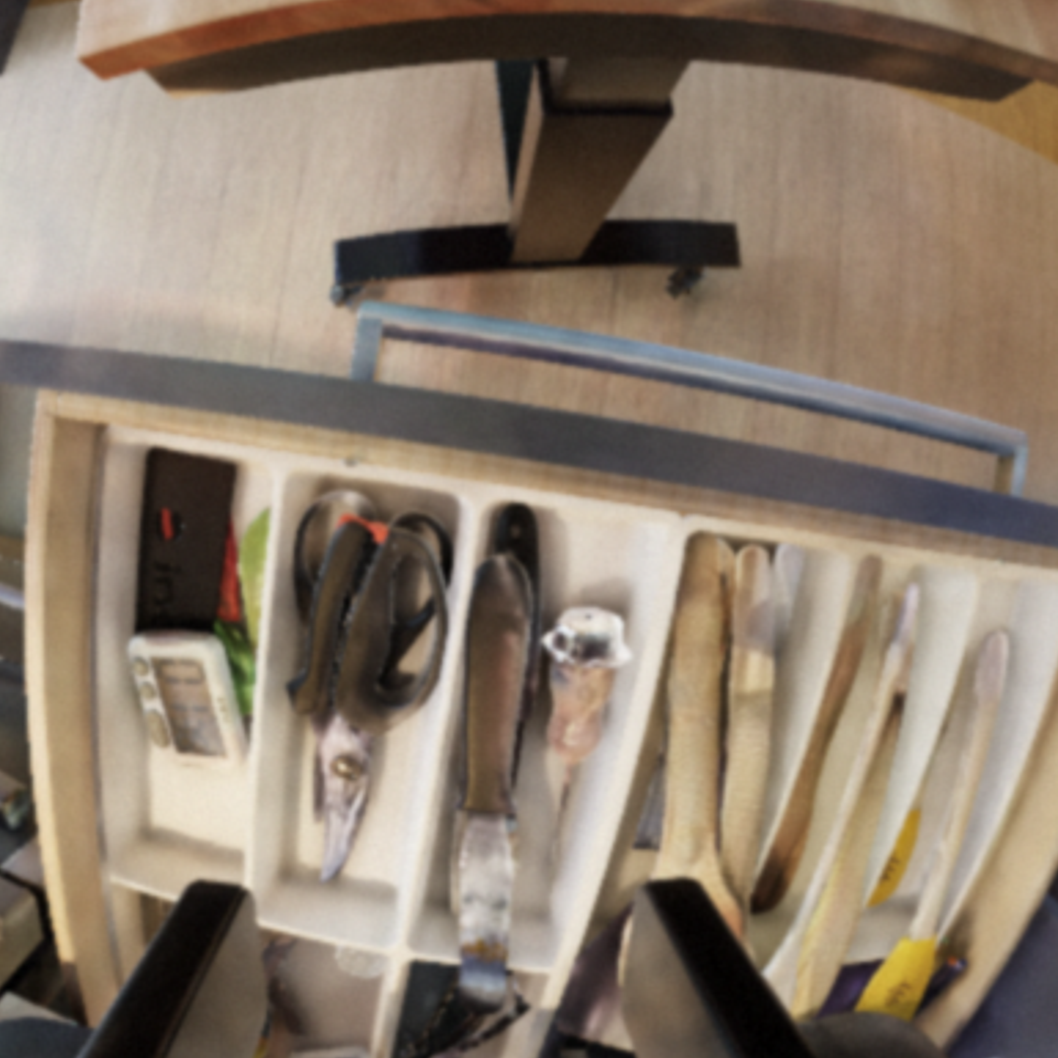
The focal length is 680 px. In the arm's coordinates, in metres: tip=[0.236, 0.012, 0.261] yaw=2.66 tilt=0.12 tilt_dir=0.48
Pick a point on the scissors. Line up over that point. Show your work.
Scissors: at (361, 699)
Going straight down, the gripper lands at: (473, 560)
Error right in the image ≈ -0.056 m
Error up in the image ≈ -0.078 m
Image right, in the arm's axes = (cos(yaw), sin(yaw)) = (cos(2.66), sin(2.66)) = (-0.886, 0.463)
Image up, in the arm's axes = (-sin(yaw), cos(yaw)) = (-0.463, -0.886)
Move = error right × image right + error up × image up = -0.056 × (-0.886, 0.463) + (-0.078) × (-0.463, -0.886) = (0.086, 0.043) m
Goal = tip + move = (0.236, 0.012) + (0.086, 0.043) = (0.322, 0.055) m
Length of the move = √(0.086² + 0.043²) = 0.096 m
Lined up already (within 0.02 m)? 0.096 ≥ 0.02, so no
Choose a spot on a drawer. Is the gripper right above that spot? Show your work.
Drawer: at (949, 520)
Going straight down, the gripper lands at: (473, 560)
Error right in the image ≈ 0.198 m
Error up in the image ≈ 0.025 m
Image right, in the arm's axes = (cos(yaw), sin(yaw)) = (cos(2.66), sin(2.66)) = (-0.886, 0.463)
Image up, in the arm's axes = (-sin(yaw), cos(yaw)) = (-0.463, -0.886)
Move = error right × image right + error up × image up = 0.198 × (-0.886, 0.463) + 0.025 × (-0.463, -0.886) = (-0.187, 0.070) m
Goal = tip + move = (0.236, 0.012) + (-0.187, 0.070) = (0.049, 0.082) m
Length of the move = √((-0.187)² + 0.070²) = 0.200 m
Lined up (within 0.02 m)? 0.200 ≥ 0.02, so no
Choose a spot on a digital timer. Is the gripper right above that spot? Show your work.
Digital timer: at (199, 669)
Going straight down, the gripper lands at: (473, 560)
Error right in the image ≈ -0.144 m
Error up in the image ≈ -0.067 m
Image right, in the arm's axes = (cos(yaw), sin(yaw)) = (cos(2.66), sin(2.66)) = (-0.886, 0.463)
Image up, in the arm's axes = (-sin(yaw), cos(yaw)) = (-0.463, -0.886)
Move = error right × image right + error up × image up = -0.144 × (-0.886, 0.463) + (-0.067) × (-0.463, -0.886) = (0.159, -0.007) m
Goal = tip + move = (0.236, 0.012) + (0.159, -0.007) = (0.395, 0.005) m
Length of the move = √(0.159² + (-0.007)²) = 0.159 m
Lined up (within 0.02 m)? 0.159 ≥ 0.02, so no
